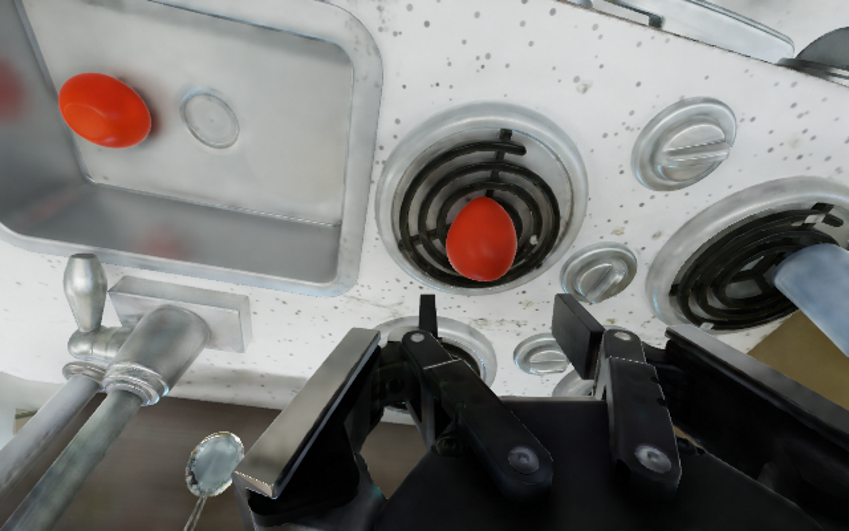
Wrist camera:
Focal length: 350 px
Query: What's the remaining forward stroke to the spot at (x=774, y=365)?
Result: approx. 9.6 cm
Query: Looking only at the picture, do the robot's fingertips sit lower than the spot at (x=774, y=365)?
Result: no
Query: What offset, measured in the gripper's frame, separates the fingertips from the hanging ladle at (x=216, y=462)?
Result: 19.2 cm to the left; 15.8 cm down; 4.6 cm forward
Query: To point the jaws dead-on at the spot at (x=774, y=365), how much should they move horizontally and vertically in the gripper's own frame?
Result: 26.0 cm to the right; 10.4 cm down
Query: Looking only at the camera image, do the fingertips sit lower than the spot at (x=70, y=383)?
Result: no
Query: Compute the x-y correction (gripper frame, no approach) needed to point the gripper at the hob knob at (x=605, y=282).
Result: 9.3 cm to the right; 1.9 cm down
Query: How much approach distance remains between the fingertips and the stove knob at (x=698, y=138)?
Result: approx. 5.0 cm
